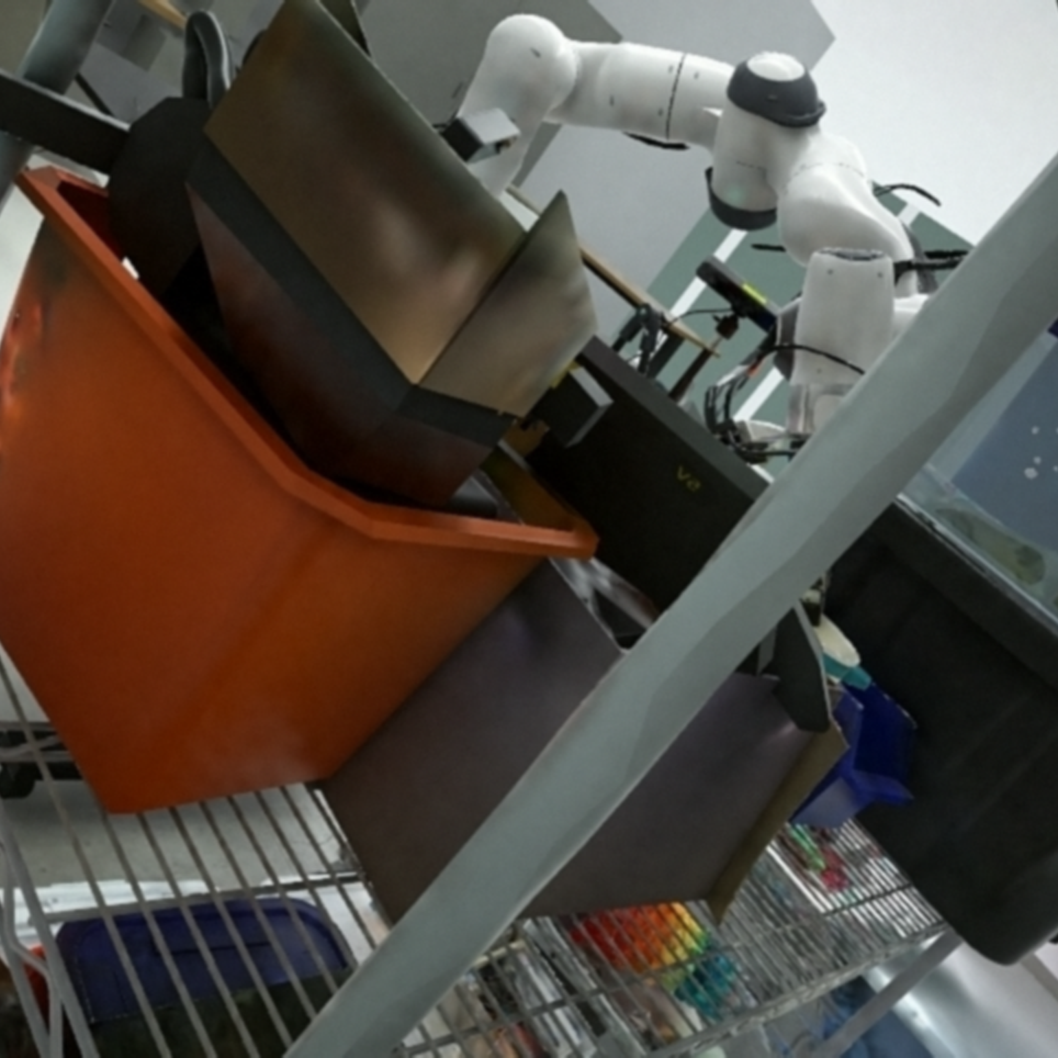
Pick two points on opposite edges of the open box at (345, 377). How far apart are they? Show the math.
True span ≈ 14.8 cm
Edges: (204, 250), (462, 483)
Span in pixels = √((462 − 204)² + (483 − 250)²) = 348 px
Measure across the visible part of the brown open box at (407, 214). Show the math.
True span ≈ 16.6 cm
Edges: (242, 65), (570, 361)
Span in pixels = √((570 − 242)² + (361 − 65)²) = 442 px
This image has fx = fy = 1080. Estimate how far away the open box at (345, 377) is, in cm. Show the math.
Depth = focal length × true span ÷ span in pixels = 1080 × 14.8 ÷ 348 = 45.9 cm
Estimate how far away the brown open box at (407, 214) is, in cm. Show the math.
Depth = focal length × true span ÷ span in pixels = 1080 × 16.6 ÷ 442 = 40.6 cm
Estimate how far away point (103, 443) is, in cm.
50.3
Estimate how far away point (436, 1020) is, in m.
1.16
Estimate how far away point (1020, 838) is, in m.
1.07
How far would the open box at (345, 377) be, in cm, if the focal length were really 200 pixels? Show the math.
Depth = focal length × true span ÷ span in pixels = 200 × 14.8 ÷ 348 = 8.5 cm
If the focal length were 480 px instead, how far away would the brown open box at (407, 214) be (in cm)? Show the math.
Depth = focal length × true span ÷ span in pixels = 480 × 16.6 ÷ 442 = 18.0 cm
